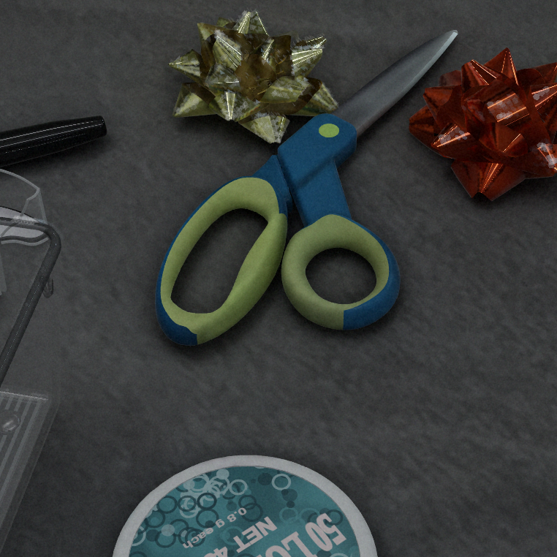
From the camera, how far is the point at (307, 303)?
It's roughly 0.441 meters from the lens.
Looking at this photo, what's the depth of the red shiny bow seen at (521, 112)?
0.481 meters, roughly.
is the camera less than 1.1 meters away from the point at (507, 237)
yes
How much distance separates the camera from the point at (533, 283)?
It's 0.460 meters away.
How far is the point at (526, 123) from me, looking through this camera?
0.482 meters.
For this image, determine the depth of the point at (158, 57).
It's roughly 0.553 meters from the lens.
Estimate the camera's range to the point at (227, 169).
0.504 meters or so.
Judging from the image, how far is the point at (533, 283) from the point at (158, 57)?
They're about 0.199 meters apart.
